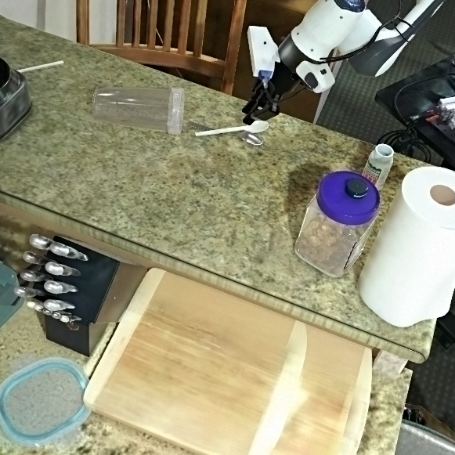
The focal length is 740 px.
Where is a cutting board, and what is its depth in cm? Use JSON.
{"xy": [201, 372], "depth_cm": 137.7}
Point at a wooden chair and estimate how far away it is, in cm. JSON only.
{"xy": [159, 56], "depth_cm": 220.9}
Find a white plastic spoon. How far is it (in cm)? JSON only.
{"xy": [254, 128], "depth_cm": 168.1}
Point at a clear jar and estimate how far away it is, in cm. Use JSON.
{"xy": [317, 250], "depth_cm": 140.7}
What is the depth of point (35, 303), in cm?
124.3
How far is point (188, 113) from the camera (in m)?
1.69
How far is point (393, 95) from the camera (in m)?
2.17
